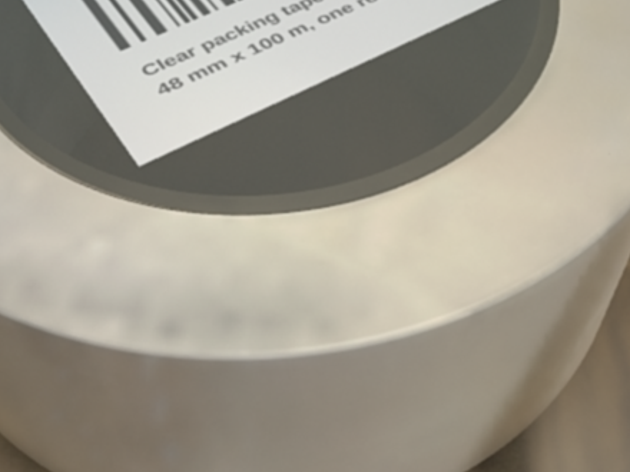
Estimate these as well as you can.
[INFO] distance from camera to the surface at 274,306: 11 centimeters
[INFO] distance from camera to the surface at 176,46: 13 centimeters
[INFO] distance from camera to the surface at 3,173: 12 centimeters
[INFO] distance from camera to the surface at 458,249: 11 centimeters
